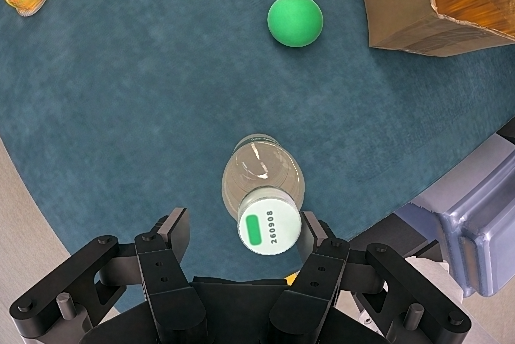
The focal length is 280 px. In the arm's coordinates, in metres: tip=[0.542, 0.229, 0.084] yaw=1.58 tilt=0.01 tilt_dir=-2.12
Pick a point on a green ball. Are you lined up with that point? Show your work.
Green ball: pixel (297, 25)
Going straight down, the gripper lands at: (243, 224)
Gap right in the picture ≈ 0.047 m
Gap up in the picture ≈ 0.159 m
Picture right, in the arm's axes = (cos(yaw), sin(yaw)) = (cos(1.58), sin(1.58)) = (-0.009, 1.000)
Picture up, in the arm's axes = (-sin(yaw), cos(yaw)) = (-1.000, -0.009)
Move = gap right × picture right + gap up × picture up = 0.047 × (-0.009, 1.000) + 0.159 × (-1.000, -0.009) = (-0.159, 0.046) m
Target = tip + move = (0.542, 0.229) + (-0.159, 0.046) = (0.383, 0.275) m
Distance to move = √((-0.159)² + 0.046²) = 0.166 m
Lined up (within 0.02 m)? 0.166 ≥ 0.02, so no
